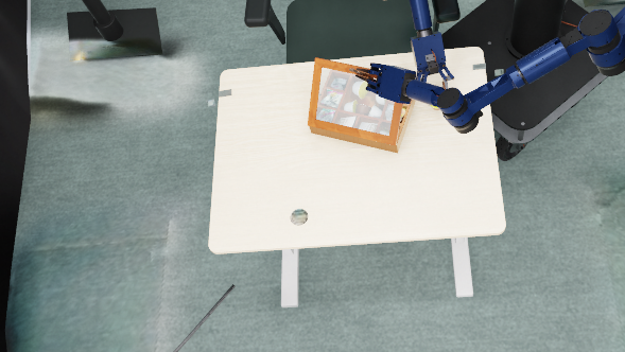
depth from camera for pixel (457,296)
2.43 m
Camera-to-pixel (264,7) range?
2.16 m
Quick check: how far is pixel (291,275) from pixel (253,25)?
0.91 m
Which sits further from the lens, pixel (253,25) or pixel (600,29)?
pixel (253,25)
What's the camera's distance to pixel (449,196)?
1.88 m
